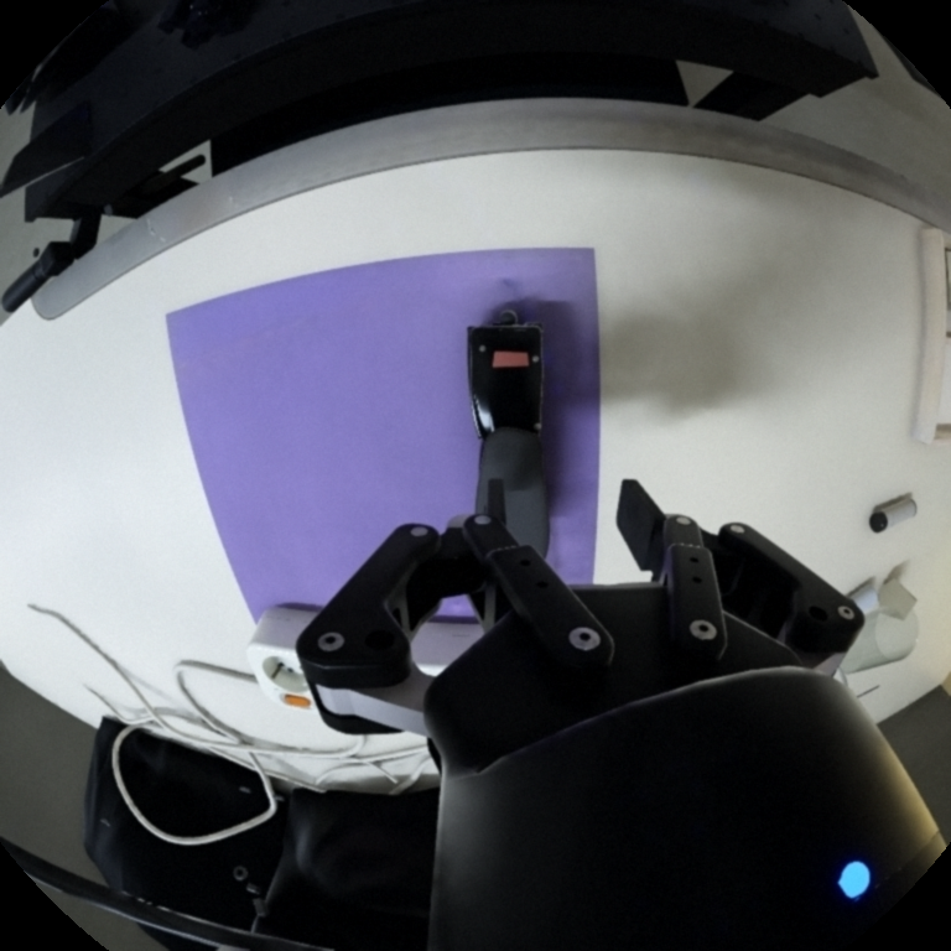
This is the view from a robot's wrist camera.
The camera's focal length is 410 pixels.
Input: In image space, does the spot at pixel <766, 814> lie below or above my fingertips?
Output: below
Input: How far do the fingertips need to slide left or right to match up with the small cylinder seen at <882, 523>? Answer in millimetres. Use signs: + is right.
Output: 301
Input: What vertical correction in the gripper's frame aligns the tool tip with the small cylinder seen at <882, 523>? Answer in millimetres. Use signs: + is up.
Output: -48
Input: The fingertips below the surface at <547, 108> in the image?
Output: yes
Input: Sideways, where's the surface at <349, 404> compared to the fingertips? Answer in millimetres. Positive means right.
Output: -108
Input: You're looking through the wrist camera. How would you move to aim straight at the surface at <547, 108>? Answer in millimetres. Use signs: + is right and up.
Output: [1, 194]
